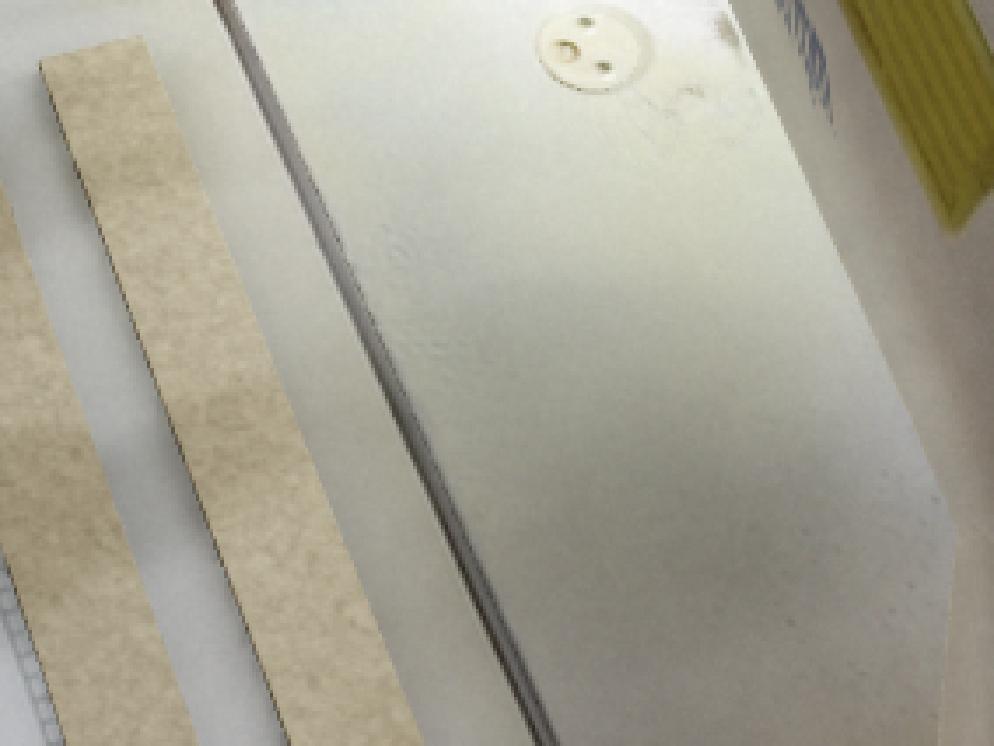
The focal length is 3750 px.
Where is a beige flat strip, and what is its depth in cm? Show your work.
Position in the image: (267, 523)
Endpoints: (171, 425), (279, 382)
Apparent span = sqrt((279 - 171)^2 + (425 - 382)^2) = 116 px
Physical span ≈ 2.4 cm
Distance from the camera = focal length * physical span / apparent span = 3750 * 2.4 / 116 = 77.6 cm
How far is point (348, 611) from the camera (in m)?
0.72
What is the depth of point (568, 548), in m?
0.73
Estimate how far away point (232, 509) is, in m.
0.73
